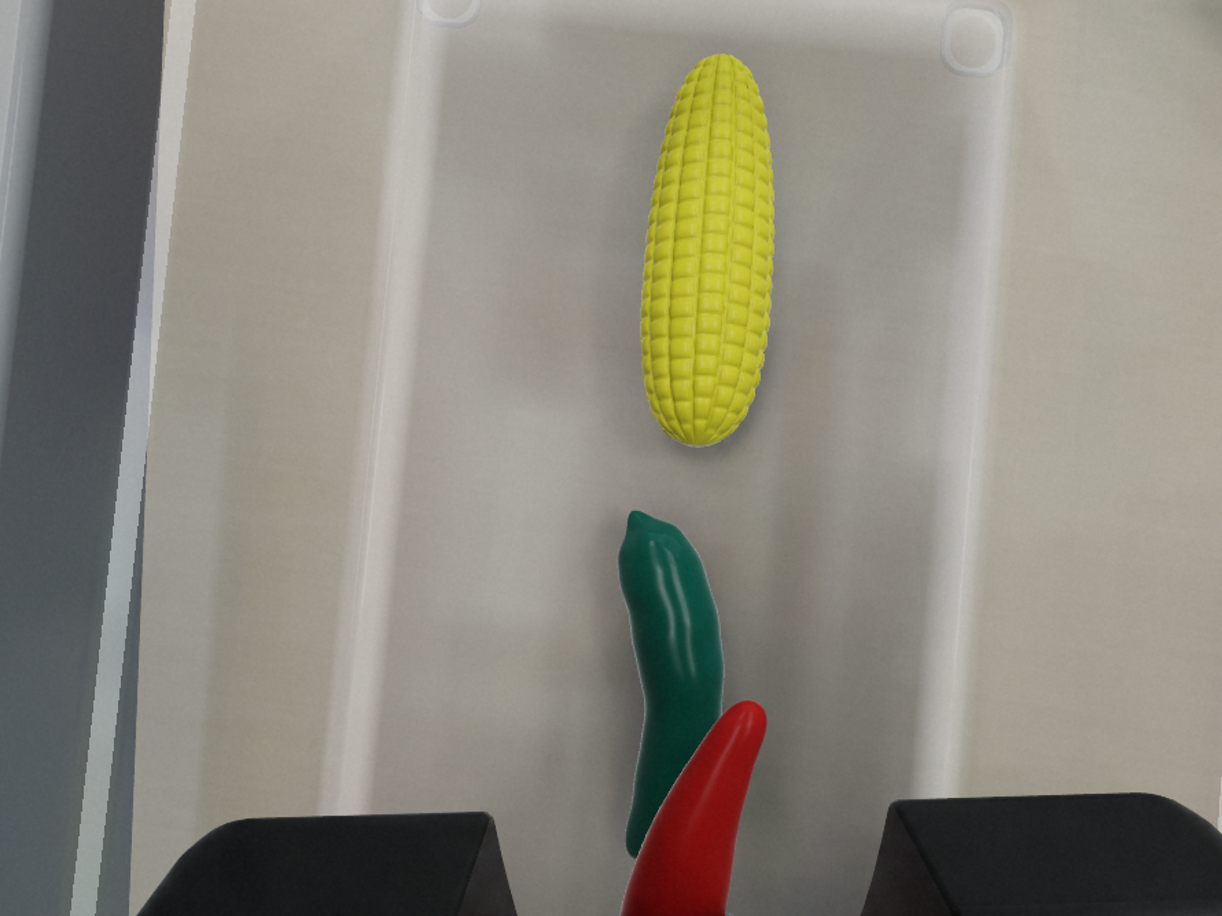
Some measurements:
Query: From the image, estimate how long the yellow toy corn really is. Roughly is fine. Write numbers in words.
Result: nine centimetres
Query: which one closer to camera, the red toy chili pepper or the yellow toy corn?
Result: the red toy chili pepper
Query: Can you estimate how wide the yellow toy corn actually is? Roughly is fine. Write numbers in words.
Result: three centimetres
